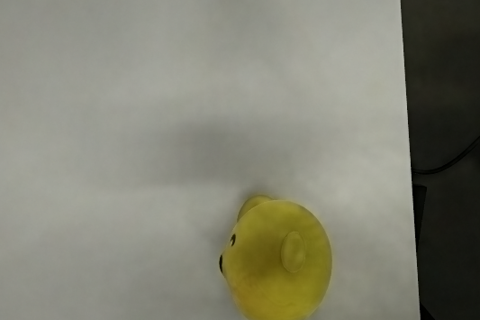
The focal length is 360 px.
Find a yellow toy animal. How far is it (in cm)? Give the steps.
Position in the image: (275, 275)
Opposite edges: (221, 253), (324, 296)
Apparent size = √((324 − 221)² + (296 − 253)²) = 112 px
Actual size ≈ 3.8 cm
Depth = focal length × actual size / apparent size = 360 × 3.8 / 112 = 12.2 cm
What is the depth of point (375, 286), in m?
0.19
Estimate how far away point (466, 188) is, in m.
0.82
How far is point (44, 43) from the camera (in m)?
0.17
